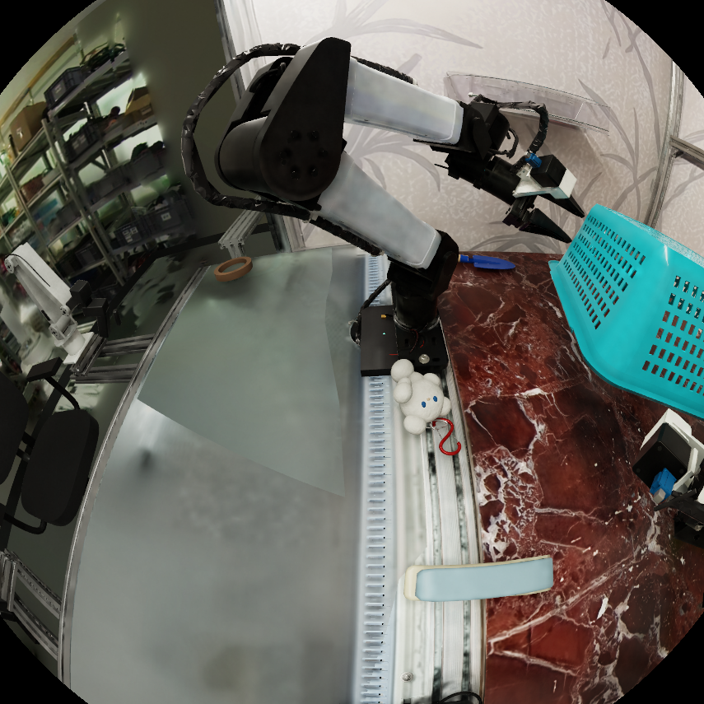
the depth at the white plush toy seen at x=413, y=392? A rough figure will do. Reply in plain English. Maybe 0.36 meters.
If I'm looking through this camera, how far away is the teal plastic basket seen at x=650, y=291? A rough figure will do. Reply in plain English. It's roughly 0.13 meters from the lens.
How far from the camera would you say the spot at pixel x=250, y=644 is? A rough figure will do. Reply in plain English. Around 0.20 meters.
